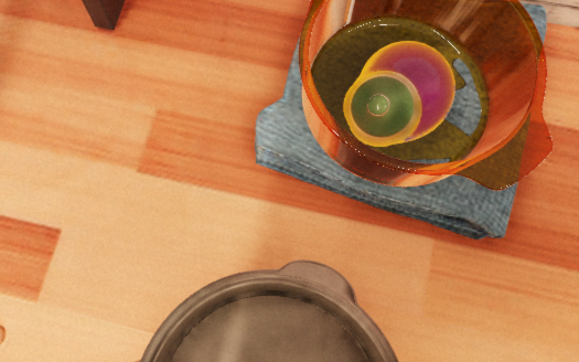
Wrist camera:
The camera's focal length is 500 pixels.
please estimate depth for the point at (90, 29)
Answer in cm. No need to be exact. Just the number. -> 22
At what distance from the camera does the point at (565, 347) appear, in cm? No need to be exact. Just the number. -> 20
Distance of the purple toy eggplant at (421, 94) from the lens, in cm? No need to be exact. Just the number. -> 17
What is the Euclidean distance between the purple toy eggplant at (421, 94) and the point at (30, 190), in cm? No need to be exact. Just the number. -> 16
How far off is the point at (30, 190) from whoever took this picture, in cm? No need to be exact. Just the number. -> 20
